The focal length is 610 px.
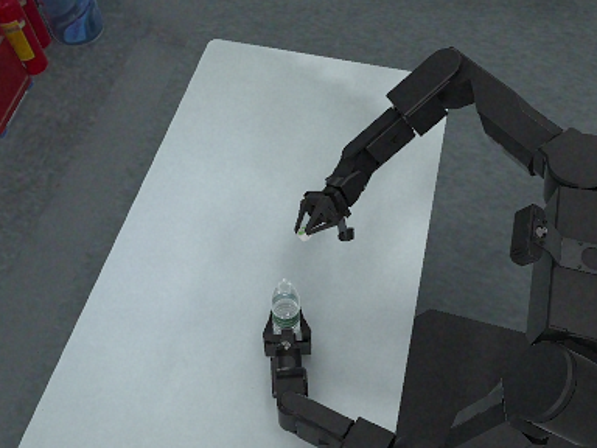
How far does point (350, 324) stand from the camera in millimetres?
1417

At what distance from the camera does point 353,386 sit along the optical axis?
4.405 ft

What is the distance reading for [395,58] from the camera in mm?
2845

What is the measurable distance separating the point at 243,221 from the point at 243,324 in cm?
28.0

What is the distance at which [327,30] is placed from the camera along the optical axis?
294.8 cm

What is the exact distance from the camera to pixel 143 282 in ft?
4.847

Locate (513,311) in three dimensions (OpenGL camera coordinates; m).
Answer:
(0.763, -0.312, -2.191)

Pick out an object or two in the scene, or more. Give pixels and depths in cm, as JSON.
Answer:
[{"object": "clear water bottle", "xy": [289, 308], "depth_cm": 126.3}]

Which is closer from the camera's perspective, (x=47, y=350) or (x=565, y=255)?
(x=565, y=255)

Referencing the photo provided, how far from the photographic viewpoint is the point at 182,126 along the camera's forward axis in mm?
1729

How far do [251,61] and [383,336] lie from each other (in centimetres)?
94.2

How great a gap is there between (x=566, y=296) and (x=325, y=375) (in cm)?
59.6

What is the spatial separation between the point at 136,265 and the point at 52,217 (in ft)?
3.581

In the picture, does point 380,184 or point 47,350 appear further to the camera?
point 47,350

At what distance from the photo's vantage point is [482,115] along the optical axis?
3.961 feet

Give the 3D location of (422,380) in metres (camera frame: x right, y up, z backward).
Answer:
(0.365, -0.462, -1.820)

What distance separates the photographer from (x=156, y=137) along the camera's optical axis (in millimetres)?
2619

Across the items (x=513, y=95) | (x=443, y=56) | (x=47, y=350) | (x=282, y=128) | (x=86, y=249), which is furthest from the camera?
(x=86, y=249)
